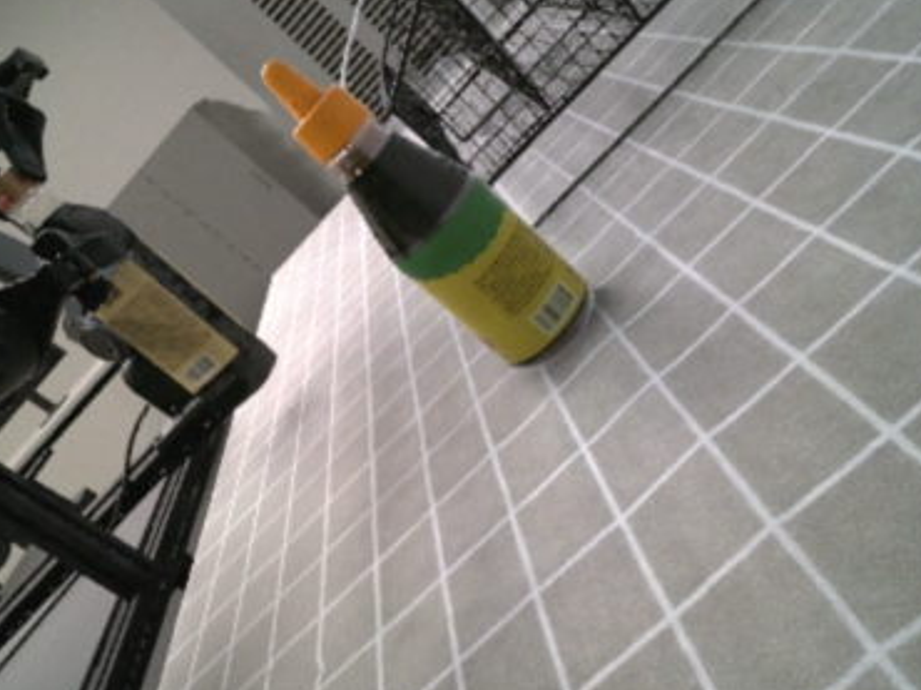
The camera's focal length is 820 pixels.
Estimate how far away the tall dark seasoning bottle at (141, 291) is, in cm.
61.7
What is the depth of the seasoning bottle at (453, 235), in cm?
36.4
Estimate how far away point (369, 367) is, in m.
0.592
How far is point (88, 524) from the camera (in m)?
0.733
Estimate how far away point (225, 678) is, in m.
0.429
